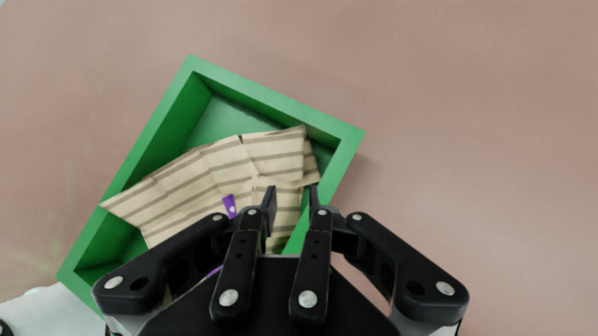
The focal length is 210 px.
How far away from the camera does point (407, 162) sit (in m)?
0.314

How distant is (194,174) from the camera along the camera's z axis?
0.980 feet

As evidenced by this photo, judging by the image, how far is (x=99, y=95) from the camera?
42.2 centimetres

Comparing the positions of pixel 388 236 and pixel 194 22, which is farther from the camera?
pixel 194 22

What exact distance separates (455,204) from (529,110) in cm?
17.2

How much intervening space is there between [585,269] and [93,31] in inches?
36.14

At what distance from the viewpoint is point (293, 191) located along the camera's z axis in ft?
1.031

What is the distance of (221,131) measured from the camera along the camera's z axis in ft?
1.192

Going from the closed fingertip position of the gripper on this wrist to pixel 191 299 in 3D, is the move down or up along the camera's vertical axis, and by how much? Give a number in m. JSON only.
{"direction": "down", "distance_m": 0.023}

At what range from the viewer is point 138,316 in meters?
0.075

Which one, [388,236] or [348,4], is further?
[348,4]

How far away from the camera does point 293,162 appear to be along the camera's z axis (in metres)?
0.293

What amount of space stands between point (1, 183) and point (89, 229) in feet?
1.087

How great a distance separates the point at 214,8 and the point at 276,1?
12.4 cm

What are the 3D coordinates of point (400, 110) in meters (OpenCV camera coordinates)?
(0.158, -0.090, 0.328)

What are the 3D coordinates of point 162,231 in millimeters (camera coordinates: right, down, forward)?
(-214, 99, 330)

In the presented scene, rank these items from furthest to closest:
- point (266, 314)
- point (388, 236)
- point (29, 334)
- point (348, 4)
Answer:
point (348, 4)
point (29, 334)
point (388, 236)
point (266, 314)

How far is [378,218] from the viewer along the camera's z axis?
1.011 feet

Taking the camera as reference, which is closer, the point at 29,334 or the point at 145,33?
the point at 29,334

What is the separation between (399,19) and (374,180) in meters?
0.274

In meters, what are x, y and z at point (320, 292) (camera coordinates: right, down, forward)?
(0.007, 0.040, 0.068)

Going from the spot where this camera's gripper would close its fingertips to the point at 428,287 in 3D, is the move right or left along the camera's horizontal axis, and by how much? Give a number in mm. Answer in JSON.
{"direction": "right", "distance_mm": 49}

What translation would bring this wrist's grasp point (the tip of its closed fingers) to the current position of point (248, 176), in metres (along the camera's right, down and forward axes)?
(-0.062, -0.011, 0.115)

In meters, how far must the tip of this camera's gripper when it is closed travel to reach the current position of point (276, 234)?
0.134

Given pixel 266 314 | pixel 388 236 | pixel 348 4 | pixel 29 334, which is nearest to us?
pixel 266 314

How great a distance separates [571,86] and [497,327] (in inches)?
13.54

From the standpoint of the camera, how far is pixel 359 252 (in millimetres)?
114
